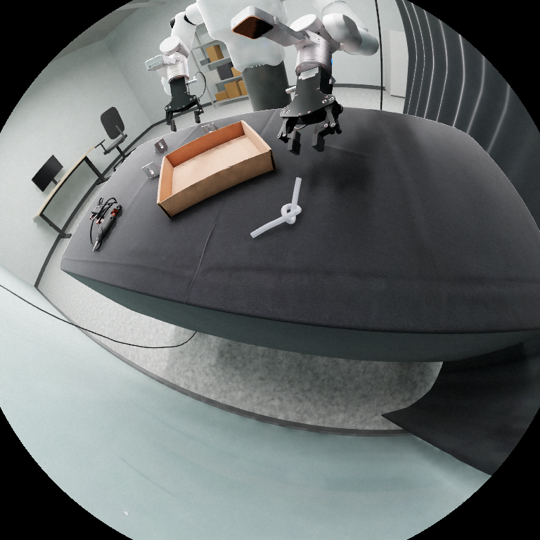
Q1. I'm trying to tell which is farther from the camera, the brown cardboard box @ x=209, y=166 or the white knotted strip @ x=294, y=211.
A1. The brown cardboard box

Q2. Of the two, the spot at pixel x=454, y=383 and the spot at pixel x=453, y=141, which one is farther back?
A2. The spot at pixel x=454, y=383

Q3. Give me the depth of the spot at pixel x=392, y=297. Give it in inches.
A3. 7.1 inches

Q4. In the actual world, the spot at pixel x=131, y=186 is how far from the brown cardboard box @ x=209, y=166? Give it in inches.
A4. 10.8 inches

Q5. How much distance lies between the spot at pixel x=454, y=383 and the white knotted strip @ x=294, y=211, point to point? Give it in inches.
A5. 33.1 inches

